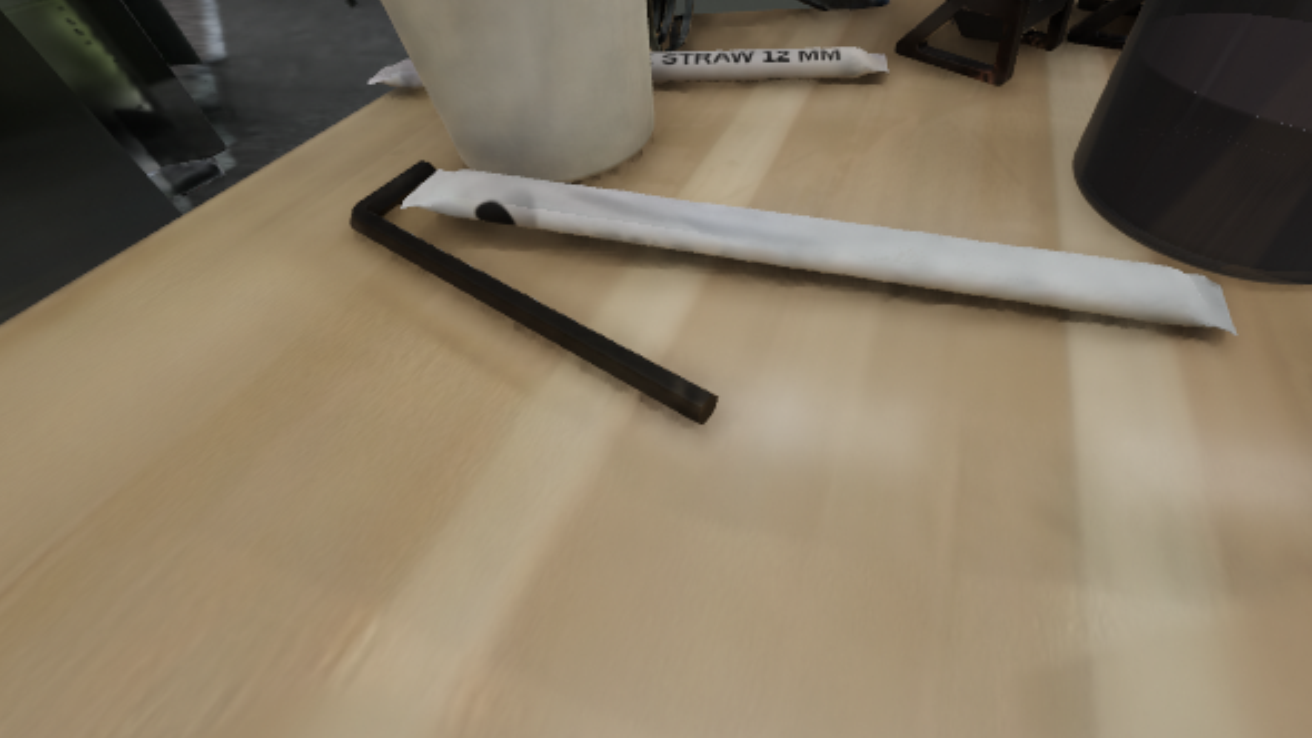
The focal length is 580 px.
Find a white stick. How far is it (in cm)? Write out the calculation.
Location: (659, 221)
Edges: (420, 186), (1225, 303)
Size in the image = √((1225 − 420)² + (303 − 186)²) = 813 px
Actual size ≈ 23.8 cm
Depth = focal length × actual size ÷ size in the image = 580 × 23.8 ÷ 813 = 17.0 cm
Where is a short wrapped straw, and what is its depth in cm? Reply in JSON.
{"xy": [803, 67], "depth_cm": 26.9}
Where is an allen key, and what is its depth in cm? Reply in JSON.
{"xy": [410, 247], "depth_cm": 18.5}
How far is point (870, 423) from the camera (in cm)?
14.2
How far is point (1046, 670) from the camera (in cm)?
10.4
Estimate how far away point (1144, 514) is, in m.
0.124
